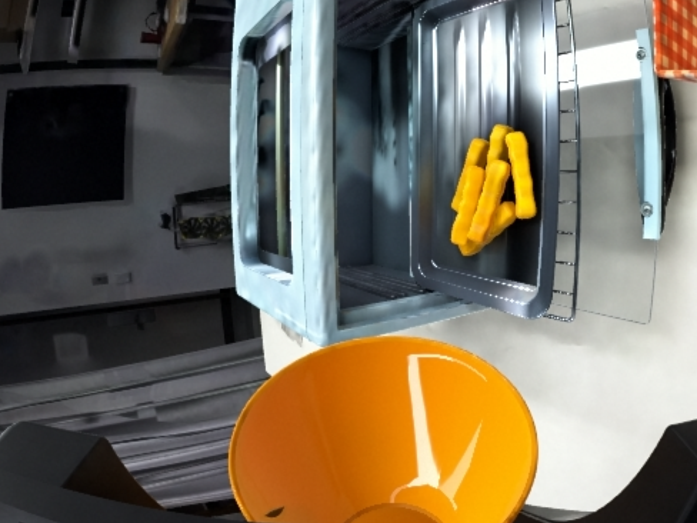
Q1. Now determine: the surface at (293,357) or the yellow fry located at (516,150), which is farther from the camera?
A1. The surface at (293,357)

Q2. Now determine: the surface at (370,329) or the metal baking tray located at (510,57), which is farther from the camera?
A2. The surface at (370,329)

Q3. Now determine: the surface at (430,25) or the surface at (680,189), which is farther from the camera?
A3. The surface at (430,25)

